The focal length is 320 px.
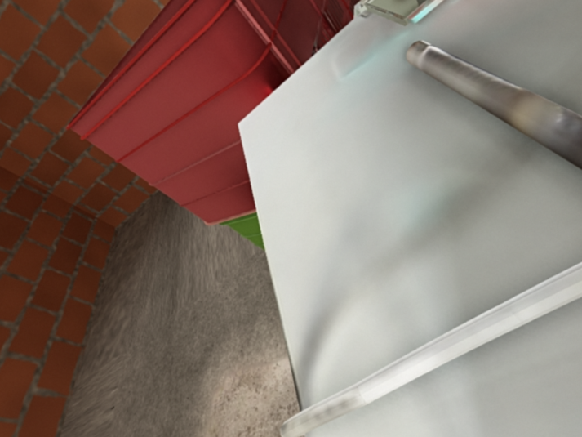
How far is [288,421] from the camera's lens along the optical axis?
87 mm

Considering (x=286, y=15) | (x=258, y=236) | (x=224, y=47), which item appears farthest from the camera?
(x=258, y=236)

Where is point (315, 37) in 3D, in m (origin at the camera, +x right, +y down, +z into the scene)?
(0.032, -0.260, 0.444)

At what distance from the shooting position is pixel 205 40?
304 mm

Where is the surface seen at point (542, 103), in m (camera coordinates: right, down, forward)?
(0.067, -0.032, 0.091)

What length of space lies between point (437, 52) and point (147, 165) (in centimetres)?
47.1

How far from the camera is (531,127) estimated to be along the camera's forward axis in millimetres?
91

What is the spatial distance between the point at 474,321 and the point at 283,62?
35.3 cm

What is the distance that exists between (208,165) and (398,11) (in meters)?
0.33

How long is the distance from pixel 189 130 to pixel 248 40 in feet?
0.50

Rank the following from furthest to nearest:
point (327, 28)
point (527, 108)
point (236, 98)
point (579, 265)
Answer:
point (327, 28)
point (236, 98)
point (527, 108)
point (579, 265)

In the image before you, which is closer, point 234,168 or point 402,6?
point 402,6

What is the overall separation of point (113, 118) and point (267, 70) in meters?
0.23

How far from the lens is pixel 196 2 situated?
27.7cm

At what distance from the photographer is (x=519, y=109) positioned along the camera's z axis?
94mm

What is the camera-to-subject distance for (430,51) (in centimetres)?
12.8

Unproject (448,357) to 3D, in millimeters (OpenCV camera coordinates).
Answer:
(30, 26, 67)

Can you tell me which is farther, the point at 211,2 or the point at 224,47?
the point at 224,47

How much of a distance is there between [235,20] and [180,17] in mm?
53

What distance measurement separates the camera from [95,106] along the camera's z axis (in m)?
0.40

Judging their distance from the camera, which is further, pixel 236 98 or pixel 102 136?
pixel 102 136

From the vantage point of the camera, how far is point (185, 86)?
13.98 inches

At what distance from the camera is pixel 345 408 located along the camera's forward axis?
7.5 cm
